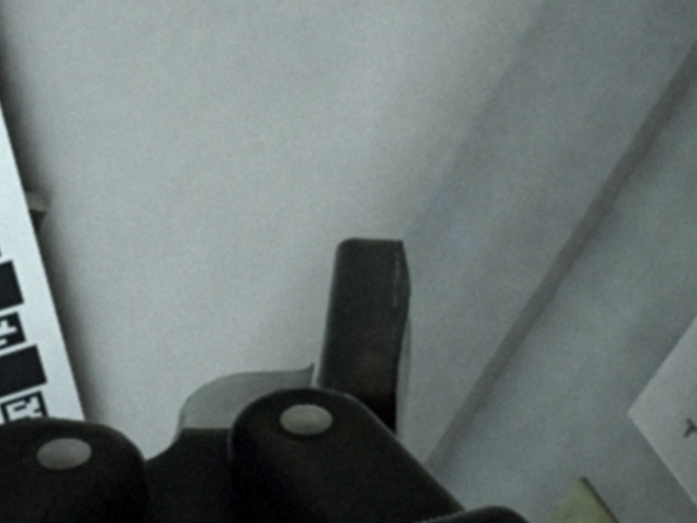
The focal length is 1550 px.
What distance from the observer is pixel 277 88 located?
2.489ft

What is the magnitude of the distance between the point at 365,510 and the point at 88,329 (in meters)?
0.715

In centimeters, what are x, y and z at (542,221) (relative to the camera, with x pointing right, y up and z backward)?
(9.8, 2.0, -78.4)

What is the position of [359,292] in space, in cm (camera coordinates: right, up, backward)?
(0.1, -0.3, -14.9)

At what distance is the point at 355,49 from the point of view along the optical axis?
764 millimetres

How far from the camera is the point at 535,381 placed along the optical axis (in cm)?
80.0

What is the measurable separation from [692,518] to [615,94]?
0.672 ft

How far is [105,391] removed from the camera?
84.8 cm

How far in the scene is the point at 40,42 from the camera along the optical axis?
0.680 m

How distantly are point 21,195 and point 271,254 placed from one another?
17.5 centimetres

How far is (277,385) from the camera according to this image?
0.137 metres

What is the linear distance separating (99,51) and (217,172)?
105 mm

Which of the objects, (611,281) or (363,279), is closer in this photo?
(363,279)

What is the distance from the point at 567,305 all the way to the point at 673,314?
70 mm

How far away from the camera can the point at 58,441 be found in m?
0.117

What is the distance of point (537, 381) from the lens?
2.622 feet

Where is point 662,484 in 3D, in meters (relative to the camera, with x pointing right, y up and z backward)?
(0.148, -0.105, -0.728)

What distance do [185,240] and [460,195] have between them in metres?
0.151

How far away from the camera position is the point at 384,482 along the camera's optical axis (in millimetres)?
113
